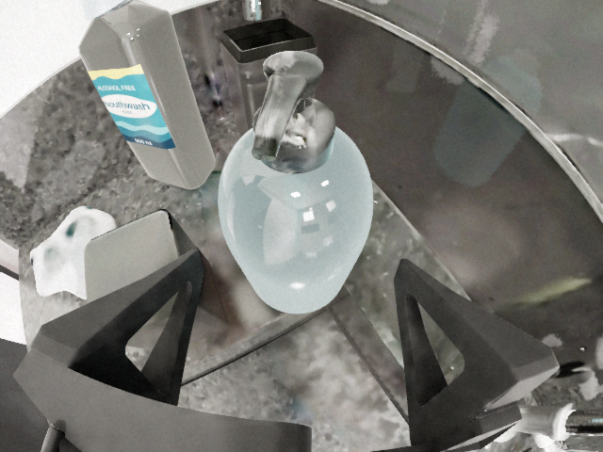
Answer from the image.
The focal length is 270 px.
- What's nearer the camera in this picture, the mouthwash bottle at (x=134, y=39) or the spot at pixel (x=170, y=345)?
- the spot at pixel (x=170, y=345)
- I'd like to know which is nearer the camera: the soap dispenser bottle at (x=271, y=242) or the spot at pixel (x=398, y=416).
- the soap dispenser bottle at (x=271, y=242)
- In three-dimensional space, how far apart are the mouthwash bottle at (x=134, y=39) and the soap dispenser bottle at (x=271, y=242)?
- 0.154 m
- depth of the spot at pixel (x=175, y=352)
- 0.089 m
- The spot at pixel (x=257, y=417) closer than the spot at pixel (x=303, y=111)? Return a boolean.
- false
